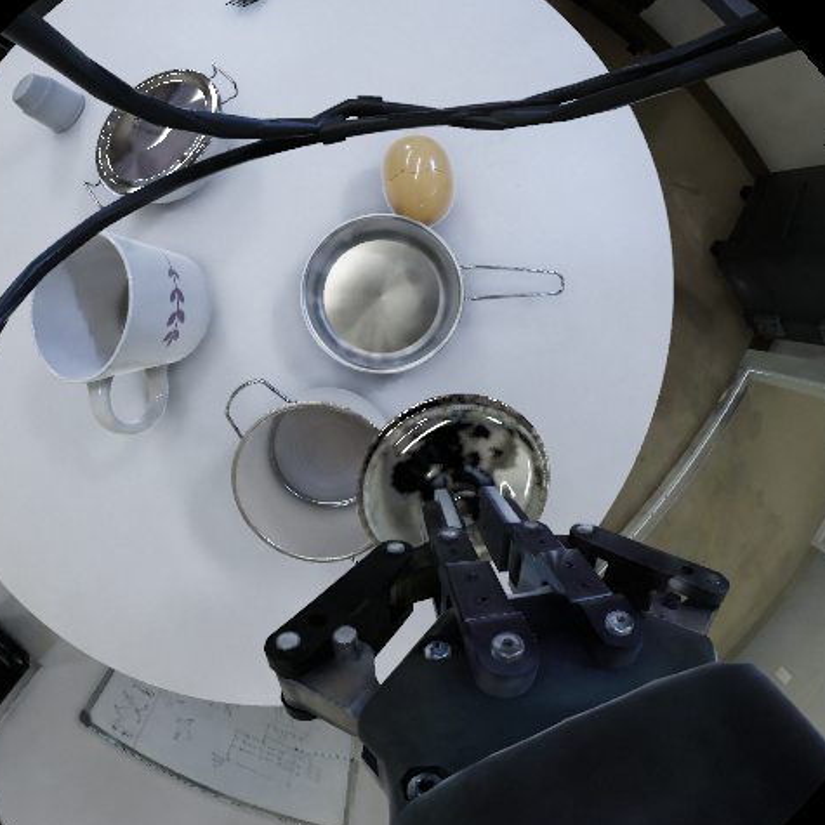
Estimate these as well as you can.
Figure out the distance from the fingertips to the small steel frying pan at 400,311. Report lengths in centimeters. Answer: 13.9 centimetres
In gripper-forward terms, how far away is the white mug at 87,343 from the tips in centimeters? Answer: 5.3 centimetres
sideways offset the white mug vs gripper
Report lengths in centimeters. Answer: left 22.5 centimetres
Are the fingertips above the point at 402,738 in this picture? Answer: yes
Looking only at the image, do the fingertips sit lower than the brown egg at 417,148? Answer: yes
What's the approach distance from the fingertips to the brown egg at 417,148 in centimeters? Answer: 6.1 centimetres
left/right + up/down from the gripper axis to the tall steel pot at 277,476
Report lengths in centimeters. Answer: left 11.0 centimetres, down 2.5 centimetres
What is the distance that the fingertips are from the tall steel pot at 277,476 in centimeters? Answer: 15.3 centimetres
